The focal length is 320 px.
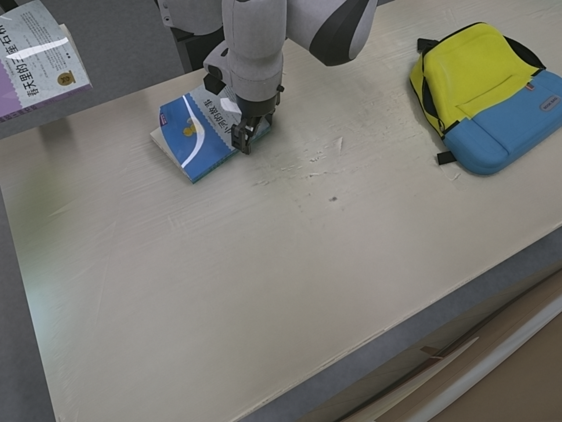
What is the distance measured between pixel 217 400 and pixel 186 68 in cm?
88.3

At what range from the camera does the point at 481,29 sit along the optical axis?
0.744 m

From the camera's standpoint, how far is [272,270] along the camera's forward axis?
1.960 feet

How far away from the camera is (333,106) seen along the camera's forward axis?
73.8 cm

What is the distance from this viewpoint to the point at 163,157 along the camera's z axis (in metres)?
0.671

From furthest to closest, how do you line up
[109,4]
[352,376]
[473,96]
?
[109,4], [352,376], [473,96]

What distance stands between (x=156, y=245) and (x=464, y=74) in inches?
31.52

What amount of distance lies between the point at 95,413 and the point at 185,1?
83.5 centimetres

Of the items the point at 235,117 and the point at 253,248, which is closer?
the point at 253,248

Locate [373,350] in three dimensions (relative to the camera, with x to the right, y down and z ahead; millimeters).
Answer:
(364, 545, 1248)

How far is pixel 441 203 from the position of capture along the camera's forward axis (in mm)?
662

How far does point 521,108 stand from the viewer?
27.54 inches

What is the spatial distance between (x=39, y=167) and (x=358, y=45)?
2.142 ft

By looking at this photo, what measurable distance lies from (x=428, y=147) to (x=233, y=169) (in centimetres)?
43.3

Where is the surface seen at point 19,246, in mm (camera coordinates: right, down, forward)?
(-486, 66, 592)

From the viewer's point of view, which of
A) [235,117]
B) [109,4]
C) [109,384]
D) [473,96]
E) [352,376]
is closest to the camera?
[109,384]

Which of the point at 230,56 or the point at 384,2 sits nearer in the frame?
the point at 230,56

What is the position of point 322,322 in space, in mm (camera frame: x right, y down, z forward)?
(74, 199, 568)

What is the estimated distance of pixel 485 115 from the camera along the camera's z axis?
2.217ft

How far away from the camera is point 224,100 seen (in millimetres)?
670

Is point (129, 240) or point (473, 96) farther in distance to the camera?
point (473, 96)

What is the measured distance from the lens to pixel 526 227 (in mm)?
651

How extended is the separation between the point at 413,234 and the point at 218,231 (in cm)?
38.7
